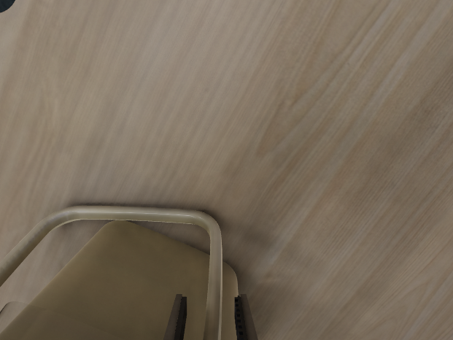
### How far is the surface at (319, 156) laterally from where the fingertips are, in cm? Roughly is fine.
Right by 9 centimeters

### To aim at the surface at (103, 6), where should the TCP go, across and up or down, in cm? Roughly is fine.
Left by 9 centimeters / up by 20 centimeters

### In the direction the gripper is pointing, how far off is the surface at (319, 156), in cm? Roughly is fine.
Approx. 6 centimeters

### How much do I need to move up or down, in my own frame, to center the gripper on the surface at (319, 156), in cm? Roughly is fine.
Up by 8 centimeters

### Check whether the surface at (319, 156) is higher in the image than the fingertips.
Yes

